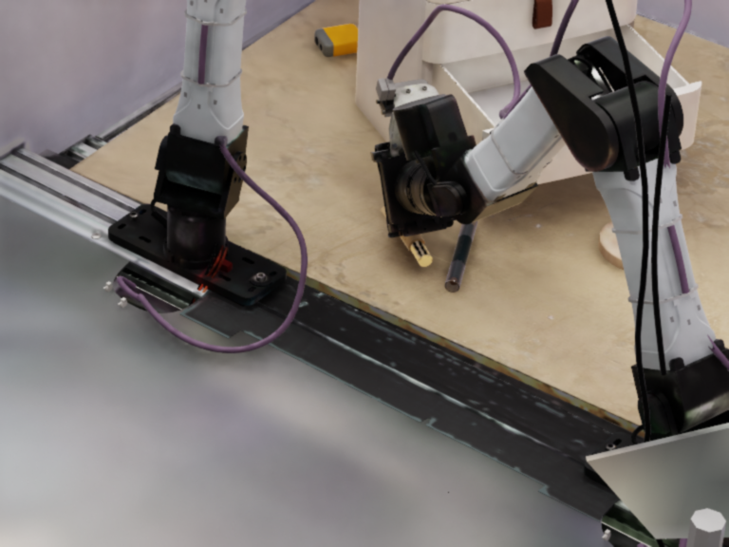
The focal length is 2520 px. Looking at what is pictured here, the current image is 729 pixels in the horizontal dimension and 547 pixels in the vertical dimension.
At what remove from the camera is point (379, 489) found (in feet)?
7.92

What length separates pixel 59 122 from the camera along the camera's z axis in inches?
114.48

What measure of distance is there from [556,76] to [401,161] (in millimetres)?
390

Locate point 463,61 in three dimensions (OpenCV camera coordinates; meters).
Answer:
(0.111, -0.237, 2.817)

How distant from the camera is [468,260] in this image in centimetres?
273.0

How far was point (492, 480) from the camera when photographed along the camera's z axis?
2.43 metres

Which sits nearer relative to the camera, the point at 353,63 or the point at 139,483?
the point at 139,483

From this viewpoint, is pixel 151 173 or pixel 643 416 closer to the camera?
pixel 643 416

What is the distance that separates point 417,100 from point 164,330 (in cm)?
35.2

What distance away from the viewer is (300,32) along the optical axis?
10.153 ft

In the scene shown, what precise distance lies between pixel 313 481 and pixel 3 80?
0.66 metres

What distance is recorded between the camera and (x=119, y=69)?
2.96 m

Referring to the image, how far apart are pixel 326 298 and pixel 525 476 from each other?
1.118 feet

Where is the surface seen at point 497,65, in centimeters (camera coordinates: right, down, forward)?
(15.0, -23.5, 284.1)

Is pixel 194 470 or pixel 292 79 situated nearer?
pixel 194 470

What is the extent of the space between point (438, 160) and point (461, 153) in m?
0.03

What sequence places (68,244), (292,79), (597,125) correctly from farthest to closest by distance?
1. (292,79)
2. (68,244)
3. (597,125)

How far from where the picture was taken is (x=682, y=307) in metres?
2.32

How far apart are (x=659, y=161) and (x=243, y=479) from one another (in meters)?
0.69

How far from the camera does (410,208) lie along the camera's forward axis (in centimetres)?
263.5

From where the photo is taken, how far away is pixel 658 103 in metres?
2.26

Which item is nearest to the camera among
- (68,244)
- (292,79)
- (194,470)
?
(194,470)

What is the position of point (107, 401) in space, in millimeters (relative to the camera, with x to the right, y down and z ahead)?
(-255, 127, 2504)
